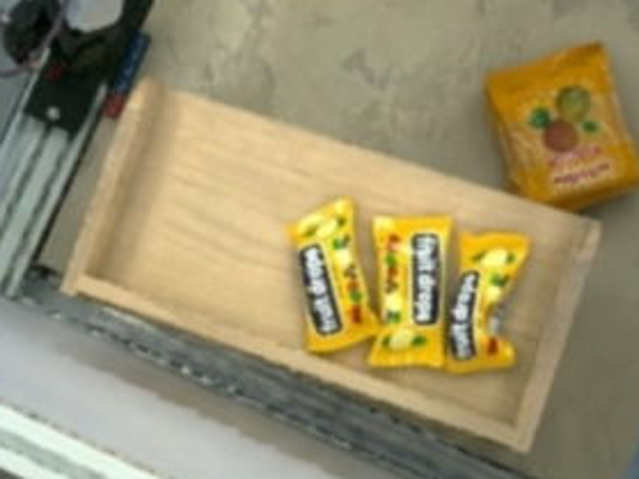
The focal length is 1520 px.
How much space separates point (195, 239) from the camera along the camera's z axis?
129.1 centimetres

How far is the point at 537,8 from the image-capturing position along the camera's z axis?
172.7 cm

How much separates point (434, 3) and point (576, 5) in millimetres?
157

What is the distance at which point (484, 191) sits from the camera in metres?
1.280

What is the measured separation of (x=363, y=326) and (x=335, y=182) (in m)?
0.125

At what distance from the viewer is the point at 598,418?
1.676m

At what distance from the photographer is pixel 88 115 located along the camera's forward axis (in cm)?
174.9

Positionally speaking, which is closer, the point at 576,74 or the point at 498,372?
the point at 498,372

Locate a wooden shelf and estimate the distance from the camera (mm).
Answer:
[195, 216], 1293 mm

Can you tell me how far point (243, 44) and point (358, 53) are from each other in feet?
0.433

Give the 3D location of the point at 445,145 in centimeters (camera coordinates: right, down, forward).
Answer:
(14.0, -10.5, 171.8)

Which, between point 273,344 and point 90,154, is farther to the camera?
point 90,154

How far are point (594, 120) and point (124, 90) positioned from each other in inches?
20.62

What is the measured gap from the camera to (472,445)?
168.2 centimetres

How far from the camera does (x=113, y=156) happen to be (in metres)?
1.251

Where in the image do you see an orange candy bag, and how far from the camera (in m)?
(541, 113), 1.643 m

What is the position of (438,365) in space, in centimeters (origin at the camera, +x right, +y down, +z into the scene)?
(9.7, 10.3, 125.2)

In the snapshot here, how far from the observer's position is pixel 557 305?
1.216m

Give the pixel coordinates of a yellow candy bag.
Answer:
(404, 310)
